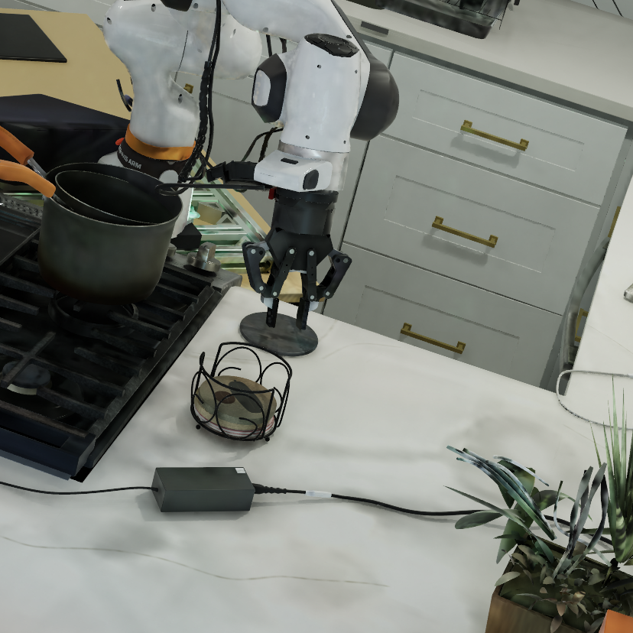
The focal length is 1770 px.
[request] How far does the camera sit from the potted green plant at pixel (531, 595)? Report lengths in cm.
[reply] 181 cm
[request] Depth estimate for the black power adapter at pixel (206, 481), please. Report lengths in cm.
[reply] 206 cm
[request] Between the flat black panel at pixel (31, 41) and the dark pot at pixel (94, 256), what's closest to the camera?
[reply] the dark pot
